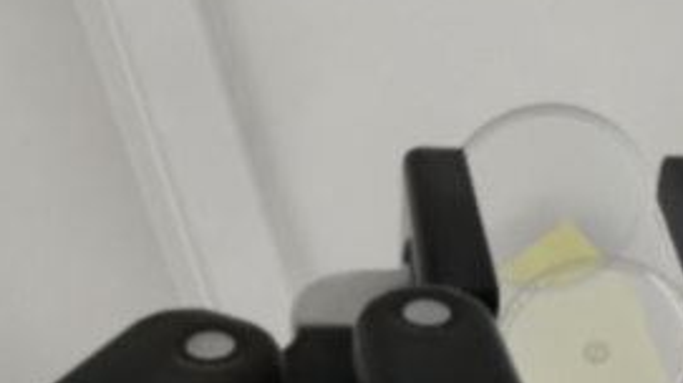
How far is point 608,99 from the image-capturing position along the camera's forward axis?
0.242m

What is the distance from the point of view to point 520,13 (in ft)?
0.769

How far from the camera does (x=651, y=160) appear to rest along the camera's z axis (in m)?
0.247

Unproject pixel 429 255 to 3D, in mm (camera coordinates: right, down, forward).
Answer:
(8, 6, 141)

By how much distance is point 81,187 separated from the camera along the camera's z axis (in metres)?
0.376

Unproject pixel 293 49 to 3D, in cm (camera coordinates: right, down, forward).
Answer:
(-0.8, -2.3, 23.6)

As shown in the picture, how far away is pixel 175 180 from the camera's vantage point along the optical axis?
0.792 ft

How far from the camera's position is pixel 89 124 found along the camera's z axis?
1.210 feet

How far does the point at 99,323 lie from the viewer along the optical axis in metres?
0.394

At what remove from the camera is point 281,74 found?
237mm

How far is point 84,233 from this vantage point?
0.382m

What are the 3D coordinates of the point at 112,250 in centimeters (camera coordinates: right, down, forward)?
(-6.0, 1.5, 38.5)
